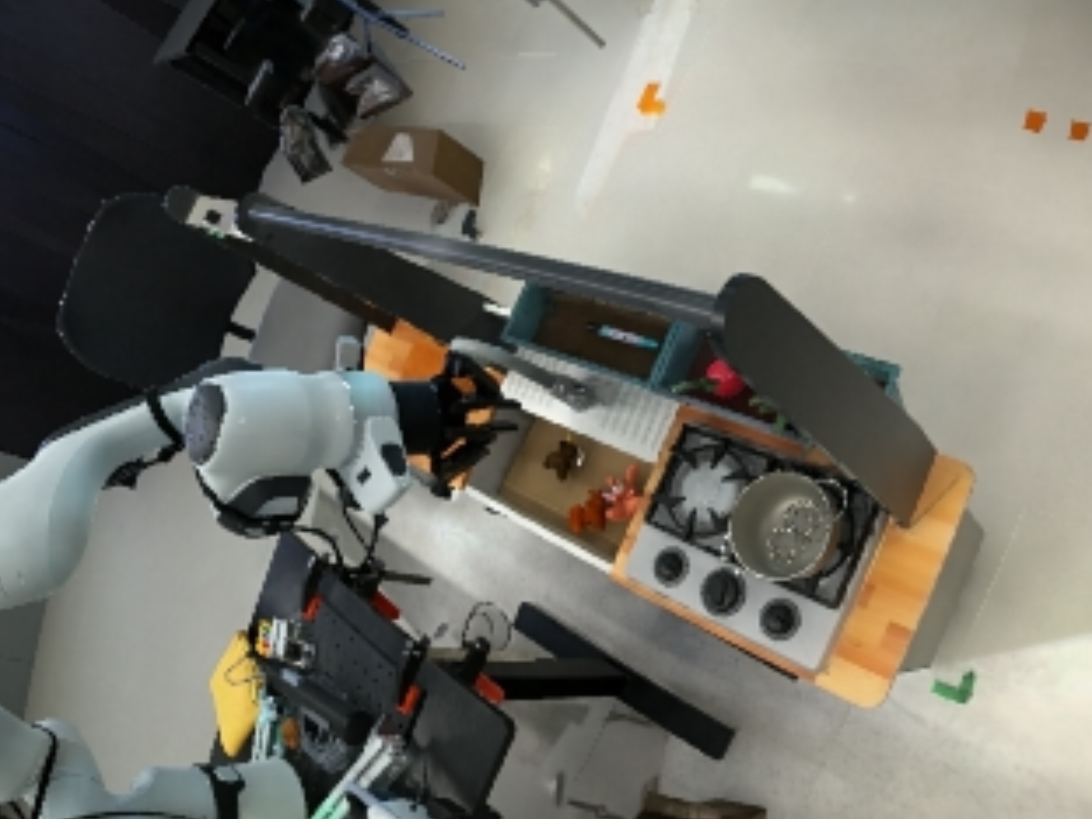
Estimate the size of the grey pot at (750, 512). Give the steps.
True size ≈ 12.4 cm
Opposite edges: (772, 580), (796, 472)
Size in pixels = √((796 - 772)² + (580 - 472)²) = 111 px
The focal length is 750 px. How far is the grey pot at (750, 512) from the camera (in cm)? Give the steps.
Depth = focal length × true size / size in pixels = 750 × 12.4 / 111 = 83.8 cm
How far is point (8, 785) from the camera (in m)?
0.56
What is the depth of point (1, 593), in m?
0.48
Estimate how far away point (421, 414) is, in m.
0.68
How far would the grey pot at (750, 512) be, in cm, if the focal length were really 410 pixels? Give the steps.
Depth = focal length × true size / size in pixels = 410 × 12.4 / 111 = 45.8 cm
